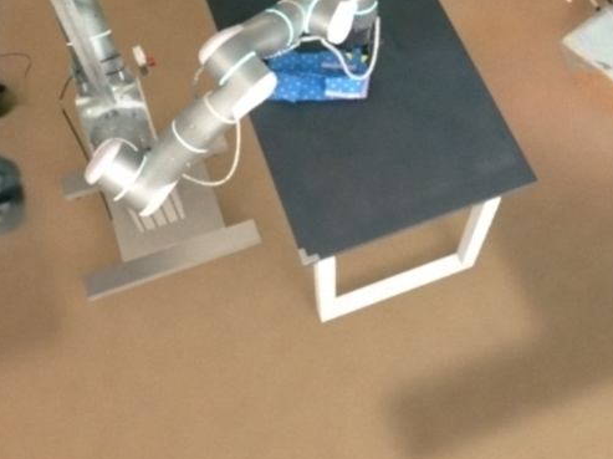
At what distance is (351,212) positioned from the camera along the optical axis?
2.14m

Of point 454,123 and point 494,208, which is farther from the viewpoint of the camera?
point 494,208

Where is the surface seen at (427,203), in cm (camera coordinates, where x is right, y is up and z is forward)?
(32.6, 6.9, 214.1)

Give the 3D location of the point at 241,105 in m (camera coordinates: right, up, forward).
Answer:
(-0.141, 0.269, 1.723)

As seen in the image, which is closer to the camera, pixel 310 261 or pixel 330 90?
pixel 310 261

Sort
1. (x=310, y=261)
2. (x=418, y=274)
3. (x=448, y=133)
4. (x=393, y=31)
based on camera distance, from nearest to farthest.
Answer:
(x=310, y=261) < (x=448, y=133) < (x=393, y=31) < (x=418, y=274)

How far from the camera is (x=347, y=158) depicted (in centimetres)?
220.3

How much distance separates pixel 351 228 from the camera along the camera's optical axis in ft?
6.96

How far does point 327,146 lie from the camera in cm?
222.1

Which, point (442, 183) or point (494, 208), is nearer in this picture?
point (442, 183)

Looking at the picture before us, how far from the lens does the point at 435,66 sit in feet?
7.60

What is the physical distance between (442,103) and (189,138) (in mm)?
828

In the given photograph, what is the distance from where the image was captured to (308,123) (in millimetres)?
2252

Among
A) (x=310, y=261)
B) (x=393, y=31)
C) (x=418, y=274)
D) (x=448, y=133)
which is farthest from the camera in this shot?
(x=418, y=274)

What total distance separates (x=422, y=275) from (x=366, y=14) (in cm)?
108.2

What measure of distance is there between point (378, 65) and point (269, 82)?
27.61 inches

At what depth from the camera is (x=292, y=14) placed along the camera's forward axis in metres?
1.88

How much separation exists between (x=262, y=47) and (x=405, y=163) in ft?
1.99

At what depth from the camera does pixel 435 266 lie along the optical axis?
2816 mm

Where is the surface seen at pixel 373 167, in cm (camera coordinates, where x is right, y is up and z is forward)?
(18.5, 17.1, 219.0)

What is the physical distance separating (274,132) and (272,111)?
70mm

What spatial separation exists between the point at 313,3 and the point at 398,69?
435 millimetres

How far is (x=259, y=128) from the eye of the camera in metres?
2.25
